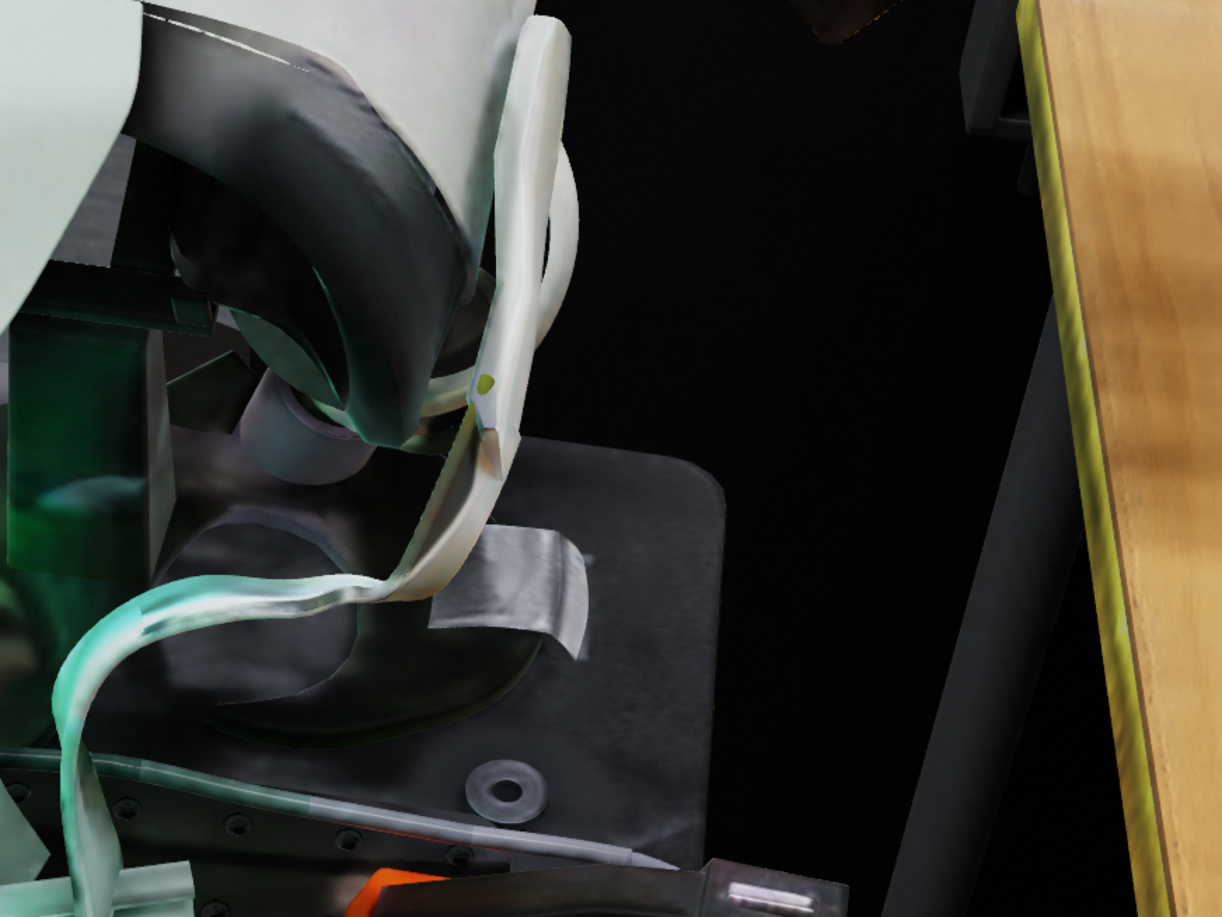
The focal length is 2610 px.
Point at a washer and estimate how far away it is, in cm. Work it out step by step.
Pixel: (534, 790)
Opposite edges: (463, 795), (549, 795)
Size in pixels = 549 - 463 = 86 px
Actual size ≈ 2.0 cm
Depth = focal length · actual size / size in pixels = 2610 · 2.0 / 86 = 60.7 cm
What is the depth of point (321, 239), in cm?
49.9
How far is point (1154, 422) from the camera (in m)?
0.742
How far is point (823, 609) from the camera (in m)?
1.306
